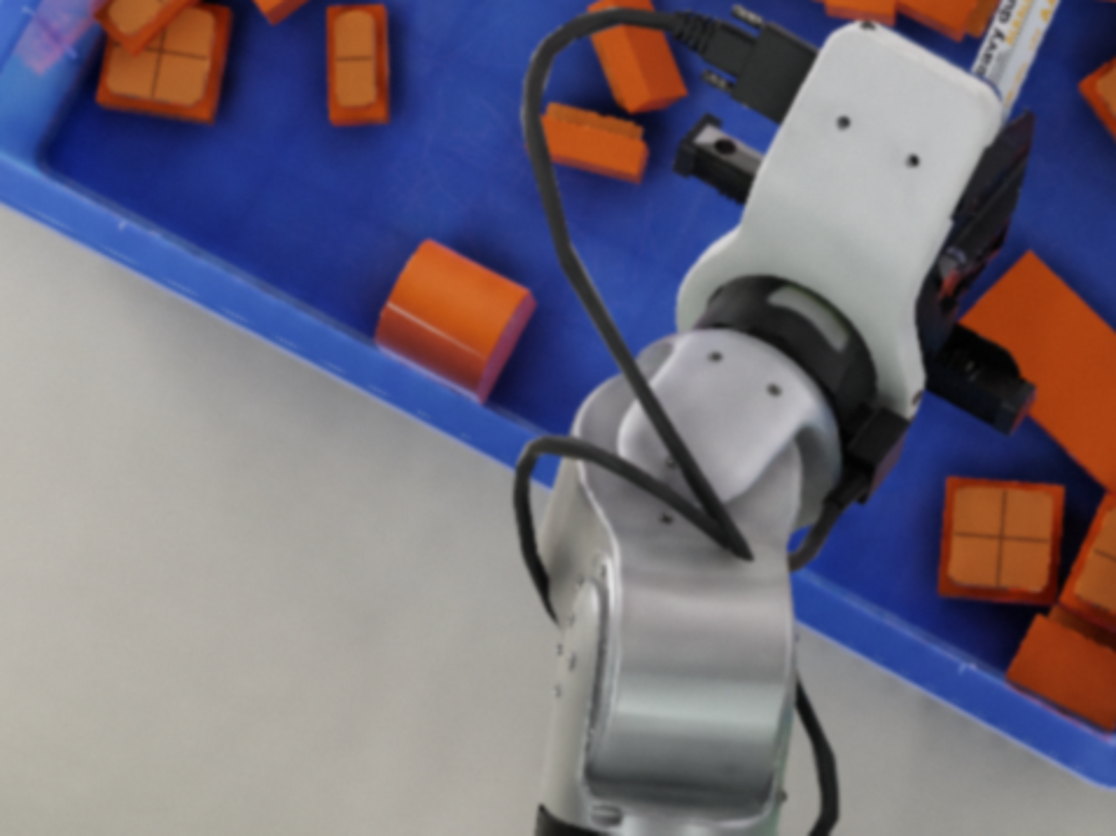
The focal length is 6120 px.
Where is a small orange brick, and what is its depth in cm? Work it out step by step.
Pixel: (365, 106)
Endpoints: (356, 4), (360, 123)
Apparent size = sqrt((360 - 356)**2 + (123 - 4)**2) = 119 px
Actual size ~ 3.3 cm
Distance = focal length * actual size / apparent size = 6120 * 3.3 / 119 = 169.7 cm
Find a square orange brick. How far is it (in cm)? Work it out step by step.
Pixel: (1019, 535)
Endpoints: (996, 602), (1006, 481)
Apparent size = sqrt((1006 - 996)**2 + (602 - 481)**2) = 121 px
Actual size ~ 3.3 cm
Distance = focal length * actual size / apparent size = 6120 * 3.3 / 121 = 166.9 cm
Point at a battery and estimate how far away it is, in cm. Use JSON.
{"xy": [1030, 19], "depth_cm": 163.4}
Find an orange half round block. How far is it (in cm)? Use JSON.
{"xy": [472, 339], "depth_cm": 164.4}
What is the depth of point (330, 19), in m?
1.685
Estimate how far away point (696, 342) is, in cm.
151.9
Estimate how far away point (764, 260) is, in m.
1.542
